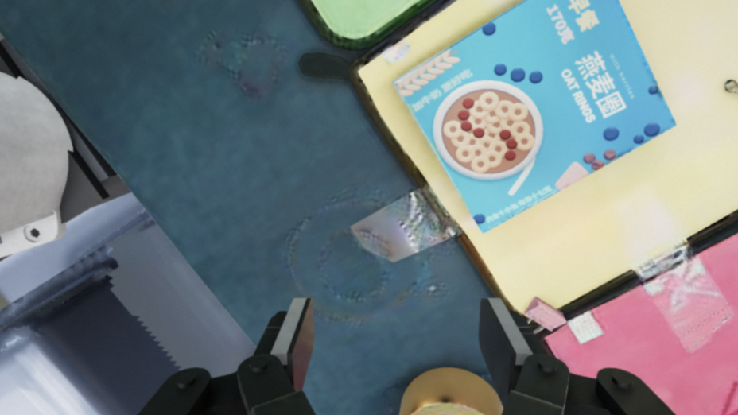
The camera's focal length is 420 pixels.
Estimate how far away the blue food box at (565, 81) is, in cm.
29.9
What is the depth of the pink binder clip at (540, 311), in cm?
39.7
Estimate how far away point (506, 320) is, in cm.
14.4
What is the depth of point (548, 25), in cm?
29.8
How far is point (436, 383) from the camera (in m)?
0.38
